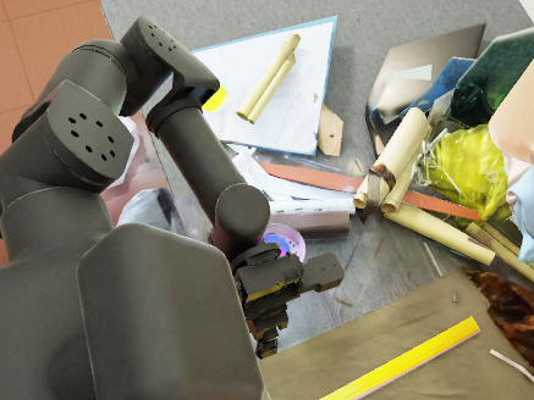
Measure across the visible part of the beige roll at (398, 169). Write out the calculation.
Real size ≈ 8.0 cm
Opposite edges: (377, 159), (412, 176)
Size in the image = √((412 - 377)² + (176 - 159)²) = 39 px
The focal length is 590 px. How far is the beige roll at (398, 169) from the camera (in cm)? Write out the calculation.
Depth = focal length · real size / size in the image = 590 · 8.0 / 39 = 121.0 cm
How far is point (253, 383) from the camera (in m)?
0.42
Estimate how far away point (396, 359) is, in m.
1.15
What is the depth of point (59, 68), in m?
0.69
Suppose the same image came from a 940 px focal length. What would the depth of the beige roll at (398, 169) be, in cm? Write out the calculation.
Depth = focal length · real size / size in the image = 940 · 8.0 / 39 = 192.8 cm
